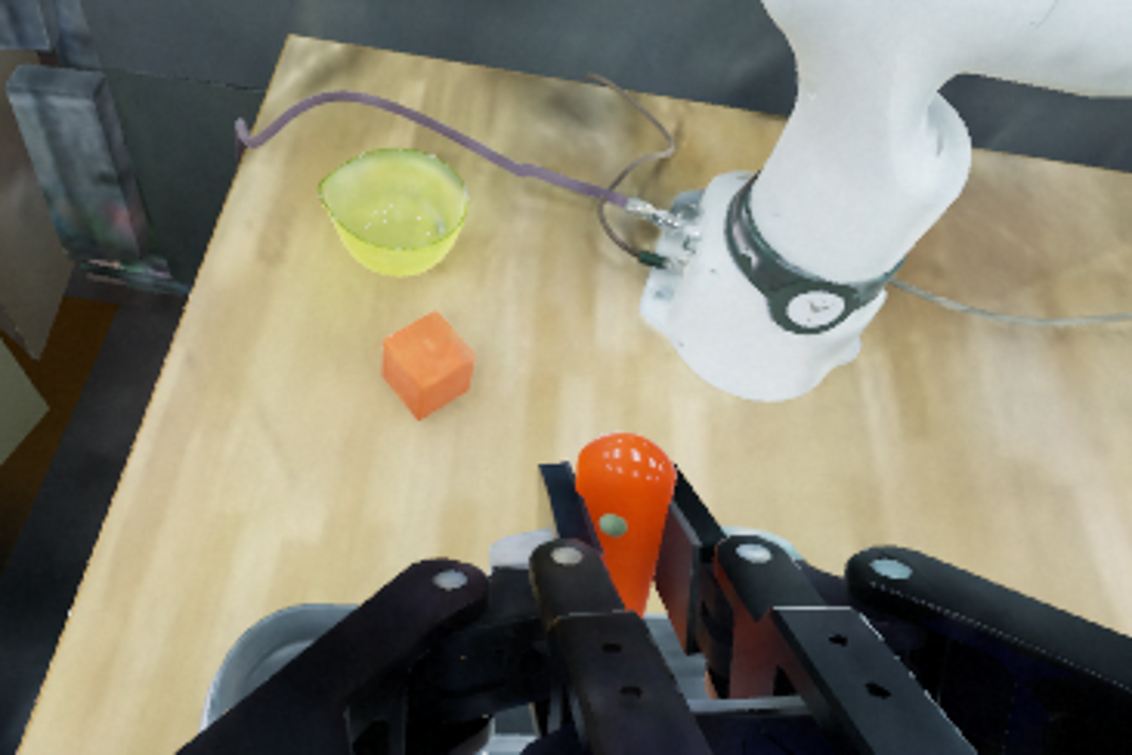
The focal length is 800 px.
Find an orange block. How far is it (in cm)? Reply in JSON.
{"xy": [419, 351], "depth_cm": 58.2}
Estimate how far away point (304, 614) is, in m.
0.380
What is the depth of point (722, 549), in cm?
12.4
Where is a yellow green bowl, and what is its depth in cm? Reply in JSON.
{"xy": [378, 199], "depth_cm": 70.8}
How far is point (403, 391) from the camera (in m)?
0.601
